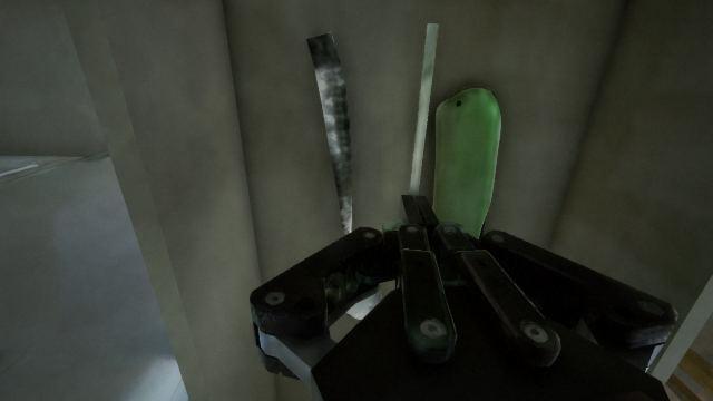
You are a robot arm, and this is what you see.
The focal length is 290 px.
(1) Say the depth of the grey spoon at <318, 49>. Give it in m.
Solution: Roughly 0.152 m.
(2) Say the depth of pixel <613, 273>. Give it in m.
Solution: Roughly 0.178 m.
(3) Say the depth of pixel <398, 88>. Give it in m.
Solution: Roughly 0.188 m.
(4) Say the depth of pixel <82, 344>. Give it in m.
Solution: Roughly 0.247 m.
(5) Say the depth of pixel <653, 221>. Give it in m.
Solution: Roughly 0.154 m.
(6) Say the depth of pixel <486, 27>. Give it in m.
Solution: Roughly 0.175 m.
